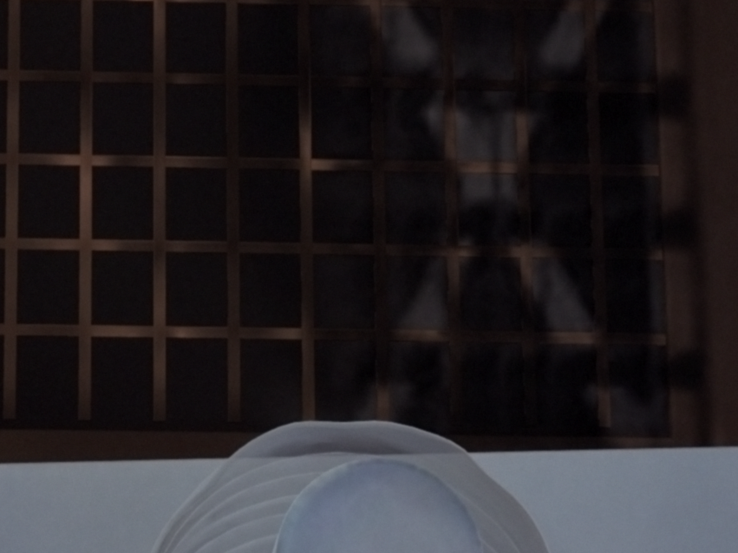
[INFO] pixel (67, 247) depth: 1.47 m
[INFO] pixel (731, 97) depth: 1.51 m
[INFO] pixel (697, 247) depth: 1.49 m
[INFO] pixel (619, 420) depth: 1.47 m
